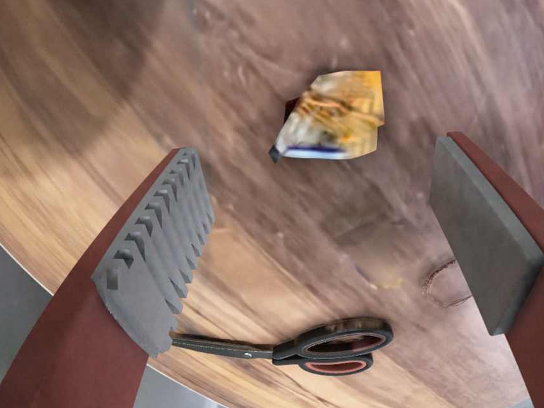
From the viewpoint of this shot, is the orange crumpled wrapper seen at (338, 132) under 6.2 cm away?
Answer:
No
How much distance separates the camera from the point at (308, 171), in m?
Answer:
0.118 m
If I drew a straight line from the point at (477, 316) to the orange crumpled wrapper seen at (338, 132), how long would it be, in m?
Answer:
0.149 m
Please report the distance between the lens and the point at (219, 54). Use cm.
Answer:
9.8 cm
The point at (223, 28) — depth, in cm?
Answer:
9.3 cm
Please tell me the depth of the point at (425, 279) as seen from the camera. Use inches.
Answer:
5.7 in
